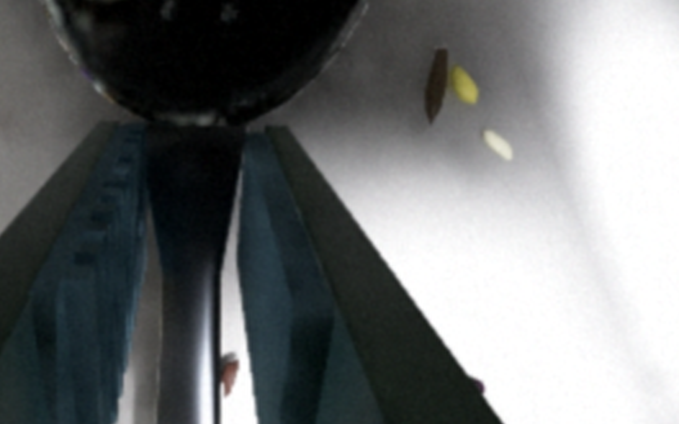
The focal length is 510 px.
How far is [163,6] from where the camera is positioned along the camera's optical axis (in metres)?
0.080

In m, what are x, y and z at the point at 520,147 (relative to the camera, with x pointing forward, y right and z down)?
(0.129, 0.034, -0.014)

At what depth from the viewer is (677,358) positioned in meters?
0.144

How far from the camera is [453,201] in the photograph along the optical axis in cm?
12.6

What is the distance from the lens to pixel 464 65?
0.123 m

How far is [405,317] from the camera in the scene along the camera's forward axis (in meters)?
0.038

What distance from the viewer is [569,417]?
0.140m

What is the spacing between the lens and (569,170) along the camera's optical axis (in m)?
0.132

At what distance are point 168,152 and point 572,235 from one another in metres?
0.095

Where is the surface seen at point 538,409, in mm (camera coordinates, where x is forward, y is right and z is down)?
(138, 40, 46)

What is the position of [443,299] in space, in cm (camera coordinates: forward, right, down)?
(12.9, 1.9, 2.0)

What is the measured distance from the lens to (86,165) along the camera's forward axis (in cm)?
5.4

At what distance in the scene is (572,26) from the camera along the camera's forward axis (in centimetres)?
12.7

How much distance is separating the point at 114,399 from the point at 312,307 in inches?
1.07
